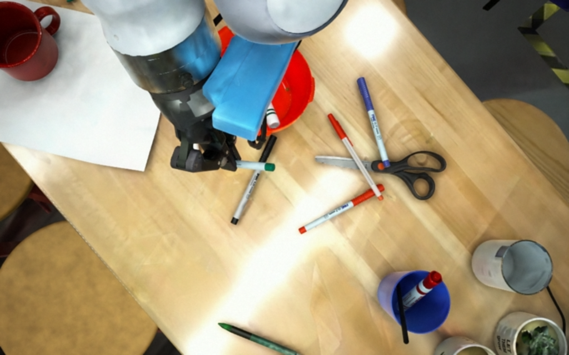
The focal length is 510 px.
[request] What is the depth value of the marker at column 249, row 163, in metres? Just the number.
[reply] 0.590
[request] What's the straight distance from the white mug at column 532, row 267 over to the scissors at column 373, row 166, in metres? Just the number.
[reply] 0.267
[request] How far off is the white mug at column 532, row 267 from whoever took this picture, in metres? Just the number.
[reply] 0.731
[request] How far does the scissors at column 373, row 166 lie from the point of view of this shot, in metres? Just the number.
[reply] 0.761
